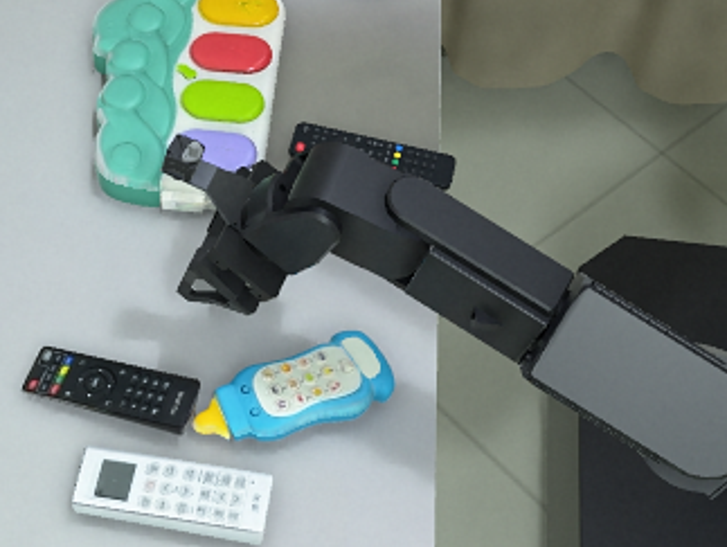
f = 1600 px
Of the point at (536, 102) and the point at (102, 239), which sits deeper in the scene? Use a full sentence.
As for the point at (536, 102) and the point at (102, 239), the farther away is the point at (536, 102).

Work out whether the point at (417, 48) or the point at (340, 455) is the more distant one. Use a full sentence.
Comparing the point at (340, 455) and the point at (417, 48), the more distant object is the point at (417, 48).

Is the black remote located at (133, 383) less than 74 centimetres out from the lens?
No.

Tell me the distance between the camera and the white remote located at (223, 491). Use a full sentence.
The distance from the camera to the white remote located at (223, 491) is 125 centimetres.

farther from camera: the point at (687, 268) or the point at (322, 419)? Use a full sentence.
Between the point at (687, 268) and the point at (322, 419), the more distant from the lens is the point at (687, 268).

